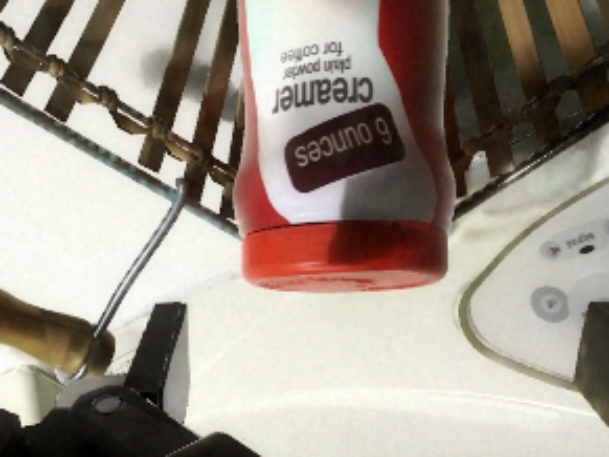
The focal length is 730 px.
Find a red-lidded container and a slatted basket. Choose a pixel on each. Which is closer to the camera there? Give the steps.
Red-lidded container: pixel (369, 116), depth ≈ 20.4 cm
Slatted basket: pixel (42, 336), depth ≈ 24.1 cm
Compare the depths: 20.4 < 24.1
Closer to the camera: red-lidded container
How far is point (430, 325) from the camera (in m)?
0.366
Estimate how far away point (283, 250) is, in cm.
20.7
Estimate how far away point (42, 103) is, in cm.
33.7
